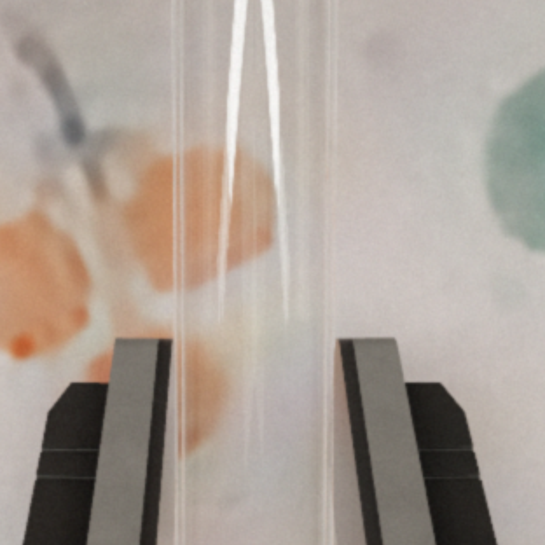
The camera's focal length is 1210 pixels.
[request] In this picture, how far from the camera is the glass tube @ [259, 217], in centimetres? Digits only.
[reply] 13.5
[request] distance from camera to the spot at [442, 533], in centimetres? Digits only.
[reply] 12.1
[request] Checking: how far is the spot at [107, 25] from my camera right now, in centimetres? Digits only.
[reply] 16.8
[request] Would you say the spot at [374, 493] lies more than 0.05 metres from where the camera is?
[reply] Yes.
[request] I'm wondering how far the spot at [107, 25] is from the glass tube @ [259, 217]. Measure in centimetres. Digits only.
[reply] 4.8
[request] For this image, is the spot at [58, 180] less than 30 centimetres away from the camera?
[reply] Yes.
